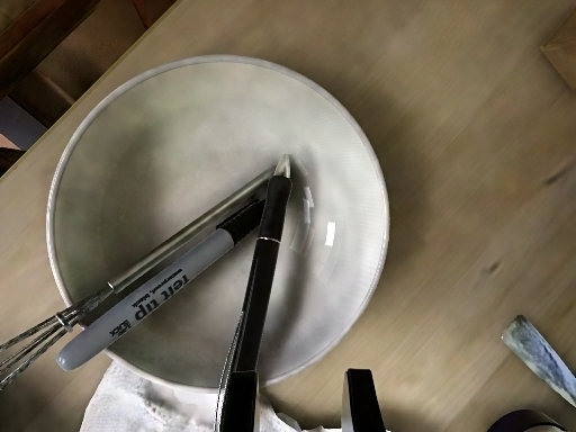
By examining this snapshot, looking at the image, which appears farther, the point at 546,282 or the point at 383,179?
the point at 546,282

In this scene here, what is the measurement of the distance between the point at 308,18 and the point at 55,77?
99.8 centimetres

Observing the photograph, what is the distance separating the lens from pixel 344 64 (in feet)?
0.746

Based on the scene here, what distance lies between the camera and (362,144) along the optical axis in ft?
0.590

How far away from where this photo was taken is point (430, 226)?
0.816ft

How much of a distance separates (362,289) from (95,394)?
0.150 meters

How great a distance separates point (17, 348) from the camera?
208 millimetres

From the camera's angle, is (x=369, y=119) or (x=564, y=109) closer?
(x=369, y=119)

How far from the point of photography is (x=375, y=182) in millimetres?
185

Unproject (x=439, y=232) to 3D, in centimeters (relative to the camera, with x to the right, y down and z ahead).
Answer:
(9.3, 1.0, 25.1)

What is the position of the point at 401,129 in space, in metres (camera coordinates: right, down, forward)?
(0.066, -0.050, 0.238)

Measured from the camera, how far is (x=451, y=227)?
0.252 metres

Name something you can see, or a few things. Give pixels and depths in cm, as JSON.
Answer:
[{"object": "grey marker", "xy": [149, 302], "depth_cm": 16.7}, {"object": "whisk", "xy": [152, 261], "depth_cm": 17.2}, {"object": "black pen", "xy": [264, 276], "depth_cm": 18.3}]

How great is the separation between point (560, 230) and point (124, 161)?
0.270 m

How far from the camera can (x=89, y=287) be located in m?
0.173

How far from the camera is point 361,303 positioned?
0.187 metres

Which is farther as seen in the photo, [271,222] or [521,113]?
[521,113]

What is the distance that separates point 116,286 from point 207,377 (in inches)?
2.26
